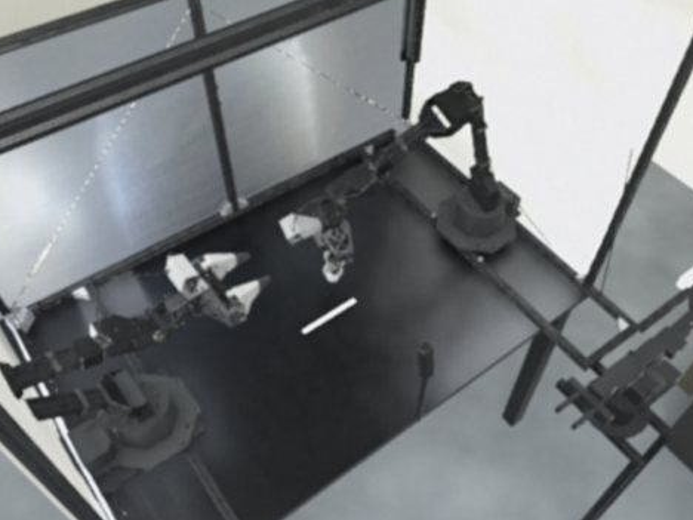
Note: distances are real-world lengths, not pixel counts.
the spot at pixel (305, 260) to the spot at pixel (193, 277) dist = 0.57 m
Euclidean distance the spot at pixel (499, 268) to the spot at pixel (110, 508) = 1.03 m
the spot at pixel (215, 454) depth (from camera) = 1.42 m
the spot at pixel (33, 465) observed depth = 0.75 m
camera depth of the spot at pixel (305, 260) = 1.74 m
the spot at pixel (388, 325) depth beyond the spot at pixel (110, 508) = 0.28 m
